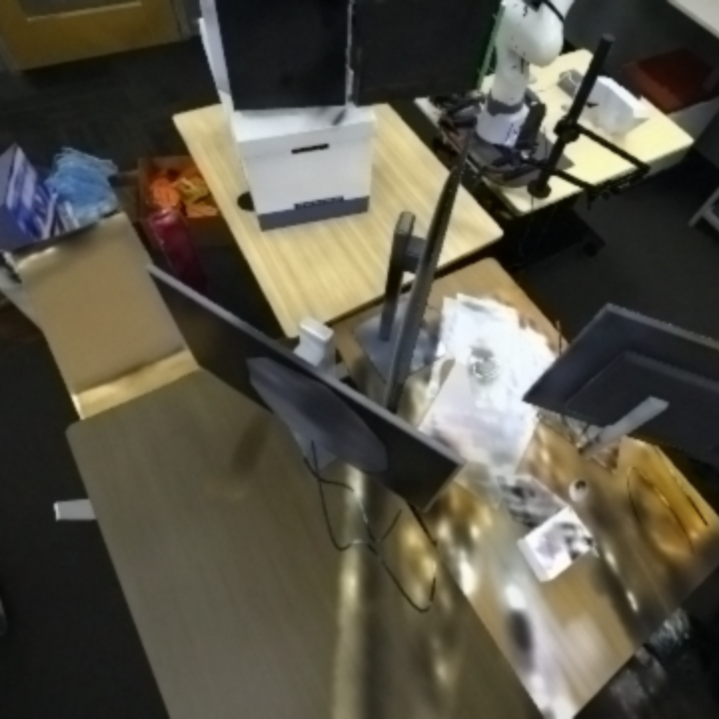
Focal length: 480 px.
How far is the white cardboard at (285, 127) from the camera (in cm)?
115.3
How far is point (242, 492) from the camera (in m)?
1.062
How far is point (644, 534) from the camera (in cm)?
114.3
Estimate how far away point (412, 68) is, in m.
1.156
